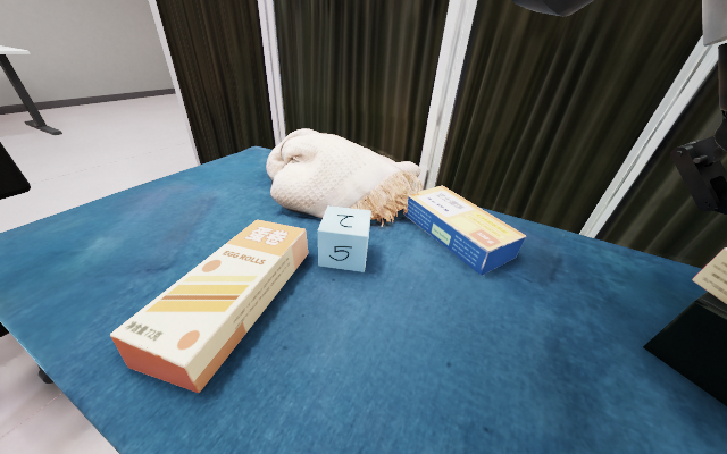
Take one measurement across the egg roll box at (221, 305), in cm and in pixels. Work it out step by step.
Actual size ≈ 10.2 cm
Edges: (193, 269), (244, 334)
Apparent size = √((244 - 193)² + (334 - 269)²) = 83 px
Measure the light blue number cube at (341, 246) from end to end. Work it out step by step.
Actual size ≈ 9.5 cm
Edges: (339, 268), (346, 207)
Apparent size = √((346 - 339)² + (268 - 207)²) = 61 px
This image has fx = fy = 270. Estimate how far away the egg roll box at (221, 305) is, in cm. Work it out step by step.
Depth = focal length × actual size / apparent size = 270 × 10.2 / 83 = 33.2 cm
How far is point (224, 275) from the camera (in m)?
0.325
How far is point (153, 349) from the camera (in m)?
0.245
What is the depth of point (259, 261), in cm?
34.7
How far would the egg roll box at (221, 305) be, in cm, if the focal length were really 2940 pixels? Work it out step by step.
Depth = focal length × actual size / apparent size = 2940 × 10.2 / 83 = 361.3 cm
